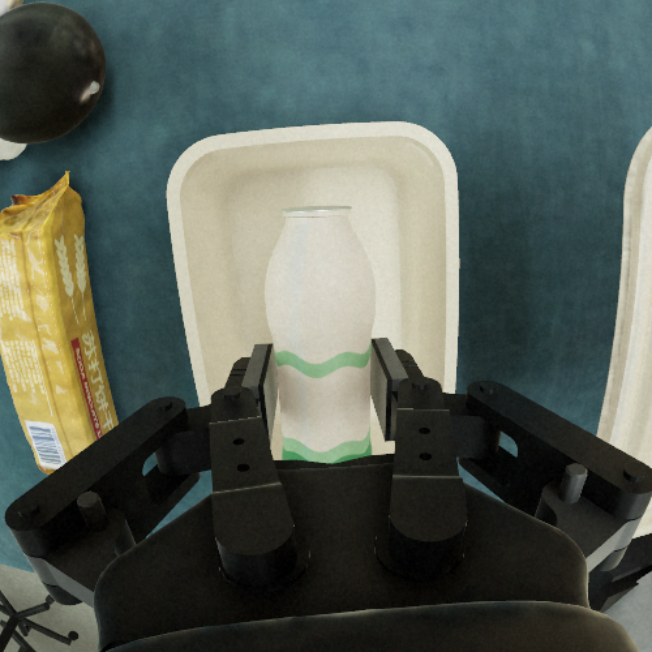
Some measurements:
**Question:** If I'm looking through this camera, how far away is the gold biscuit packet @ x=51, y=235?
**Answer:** 17.7 cm

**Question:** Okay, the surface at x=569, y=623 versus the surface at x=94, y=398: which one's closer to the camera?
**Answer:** the surface at x=569, y=623

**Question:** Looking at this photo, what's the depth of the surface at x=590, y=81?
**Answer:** 19.7 cm

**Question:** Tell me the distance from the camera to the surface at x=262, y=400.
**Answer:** 12.2 cm

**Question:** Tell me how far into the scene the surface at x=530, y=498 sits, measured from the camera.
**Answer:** 9.0 cm

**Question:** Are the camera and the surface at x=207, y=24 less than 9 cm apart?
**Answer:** no

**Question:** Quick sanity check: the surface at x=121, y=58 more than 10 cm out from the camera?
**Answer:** yes

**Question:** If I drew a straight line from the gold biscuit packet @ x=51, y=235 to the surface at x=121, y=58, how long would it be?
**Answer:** 10.8 cm

